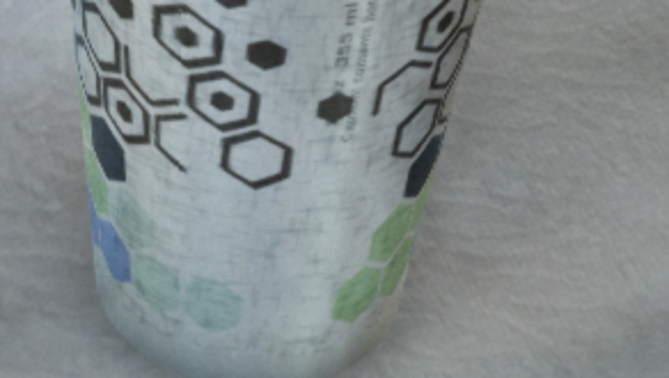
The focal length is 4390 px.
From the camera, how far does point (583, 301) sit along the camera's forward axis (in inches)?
33.82

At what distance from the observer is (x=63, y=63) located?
0.889 metres

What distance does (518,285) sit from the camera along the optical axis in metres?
0.861

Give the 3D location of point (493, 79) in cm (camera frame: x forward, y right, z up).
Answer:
(91.0, 3.3, 2.3)

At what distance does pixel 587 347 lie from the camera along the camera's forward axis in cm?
84.8

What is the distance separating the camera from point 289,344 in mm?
819

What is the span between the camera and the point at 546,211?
2.884ft

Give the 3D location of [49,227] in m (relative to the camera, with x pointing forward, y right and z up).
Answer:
(0.857, -0.056, -0.008)

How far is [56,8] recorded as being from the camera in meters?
0.895

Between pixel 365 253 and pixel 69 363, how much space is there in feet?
0.205

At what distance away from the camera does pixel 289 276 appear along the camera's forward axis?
0.806 metres

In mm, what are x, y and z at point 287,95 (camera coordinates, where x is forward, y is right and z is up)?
(773, -8, 17)

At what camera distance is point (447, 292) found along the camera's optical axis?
85.7 cm
